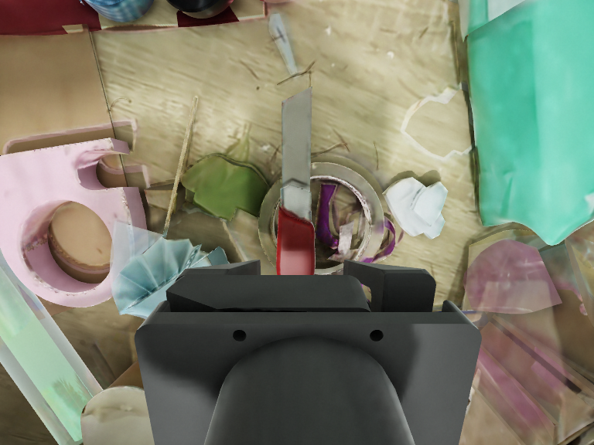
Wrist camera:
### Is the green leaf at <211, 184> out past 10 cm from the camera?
yes

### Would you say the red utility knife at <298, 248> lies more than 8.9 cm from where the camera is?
yes

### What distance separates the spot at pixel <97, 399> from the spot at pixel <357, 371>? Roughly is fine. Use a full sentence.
A string stretched from the spot at pixel <97, 399> to the spot at pixel <357, 371> would measure 20 cm.

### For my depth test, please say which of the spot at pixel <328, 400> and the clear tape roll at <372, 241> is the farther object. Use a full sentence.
Between the clear tape roll at <372, 241> and the spot at pixel <328, 400>, the one that lies farther from the camera is the clear tape roll at <372, 241>.

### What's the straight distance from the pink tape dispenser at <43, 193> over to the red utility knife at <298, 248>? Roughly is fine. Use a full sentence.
As the crow flies, the pink tape dispenser at <43, 193> to the red utility knife at <298, 248> is 18 cm.

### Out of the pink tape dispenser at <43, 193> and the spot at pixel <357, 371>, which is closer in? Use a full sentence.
Of the two, the pink tape dispenser at <43, 193> and the spot at pixel <357, 371>, the one nearest the camera is the spot at pixel <357, 371>.

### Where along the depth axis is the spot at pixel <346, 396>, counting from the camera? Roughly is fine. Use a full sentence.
The spot at pixel <346, 396> lies at roughly 7 cm from the camera.

